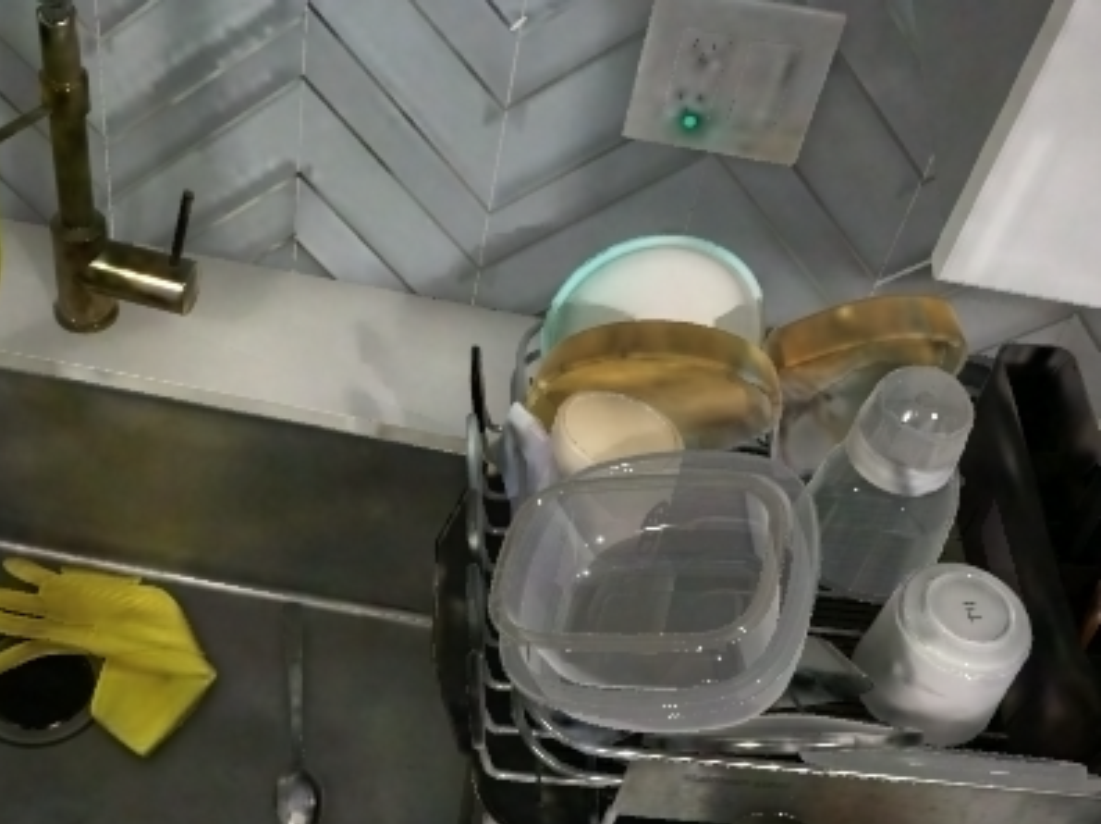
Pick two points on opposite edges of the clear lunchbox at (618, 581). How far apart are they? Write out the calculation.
True size ≈ 15.6 cm
Endpoints: (490, 581), (778, 581)
Size in pixels = 778 - 490 = 288 px
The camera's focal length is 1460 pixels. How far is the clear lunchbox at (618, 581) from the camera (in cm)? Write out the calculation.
Distance from the camera = focal length * true size / size in pixels = 1460 * 15.6 / 288 = 79.1 cm
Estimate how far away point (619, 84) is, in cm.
101.3
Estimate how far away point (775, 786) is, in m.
0.783
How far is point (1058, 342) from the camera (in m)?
1.110
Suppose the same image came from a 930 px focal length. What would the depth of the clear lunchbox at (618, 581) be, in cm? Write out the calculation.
Distance from the camera = focal length * true size / size in pixels = 930 * 15.6 / 288 = 50.4 cm
